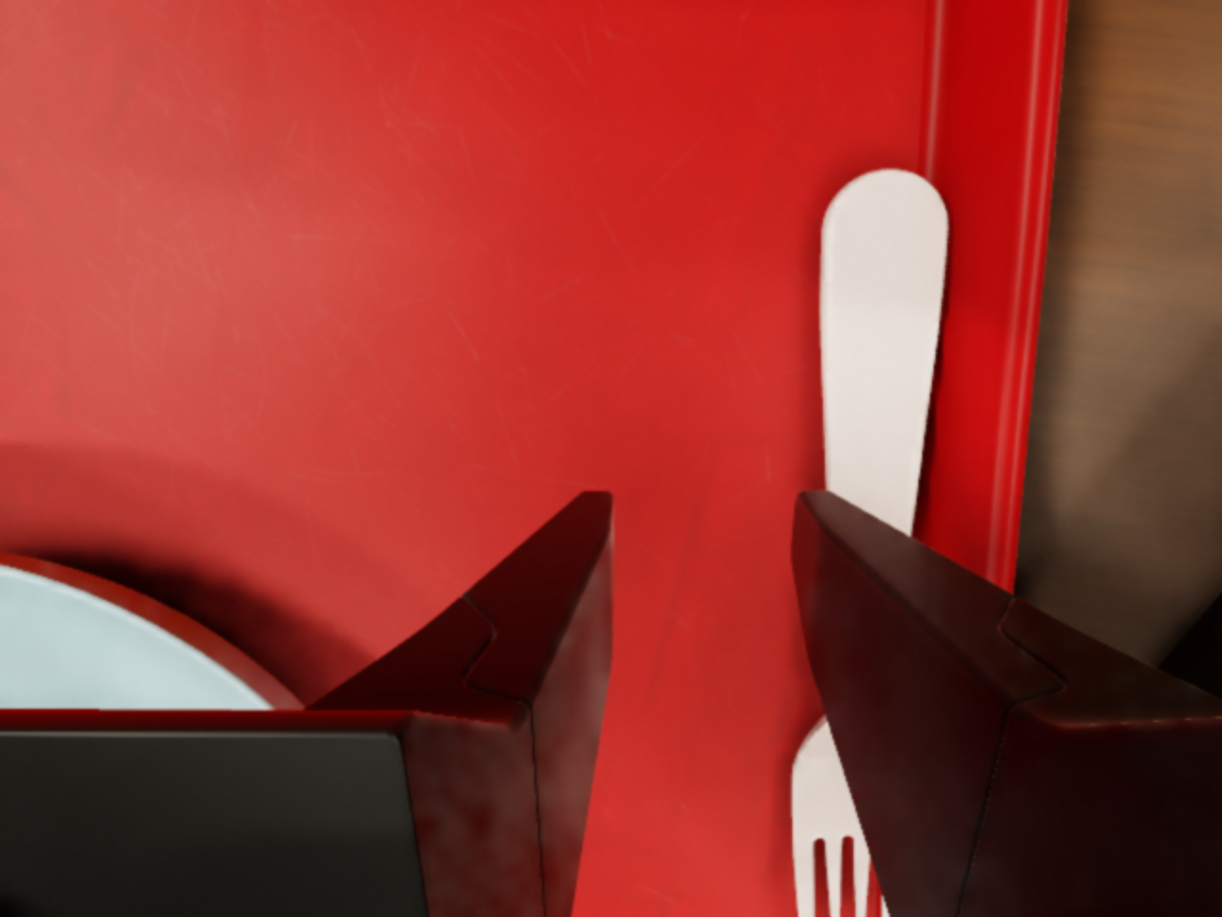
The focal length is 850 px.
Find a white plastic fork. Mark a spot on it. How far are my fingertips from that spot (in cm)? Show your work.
Where the fingertips would meet: pixel (702, 529), depth ≈ 11.0 cm
White plastic fork: pixel (863, 352), depth ≈ 15.2 cm
Forward = object depth − fingertip depth = 15.2 − 11.0 = 4.2 cm
Right of the fingertips ≈ 3.4 cm
Down from the fingertips ≈ -2.8 cm
Distance = √(forward² + right² + down²) = √(4.2² + 3.4² + (-2.8)²) = 6.1 cm
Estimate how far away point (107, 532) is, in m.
0.169
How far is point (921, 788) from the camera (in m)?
0.072
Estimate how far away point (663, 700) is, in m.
0.178
